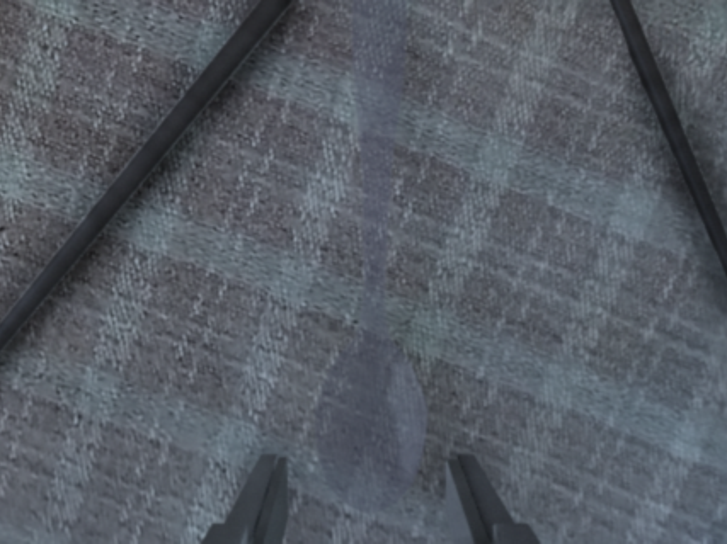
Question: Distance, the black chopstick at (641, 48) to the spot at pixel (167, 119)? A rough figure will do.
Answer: Looks like 12 cm.

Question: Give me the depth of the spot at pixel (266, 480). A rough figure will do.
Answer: The spot at pixel (266, 480) sits about 15 cm away.

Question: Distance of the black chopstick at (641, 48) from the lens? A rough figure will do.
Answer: 16 cm or so.

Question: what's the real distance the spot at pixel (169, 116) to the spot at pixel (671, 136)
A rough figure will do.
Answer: Roughly 13 cm in a straight line.

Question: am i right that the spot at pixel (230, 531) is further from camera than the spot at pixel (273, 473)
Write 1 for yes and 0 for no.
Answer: 0

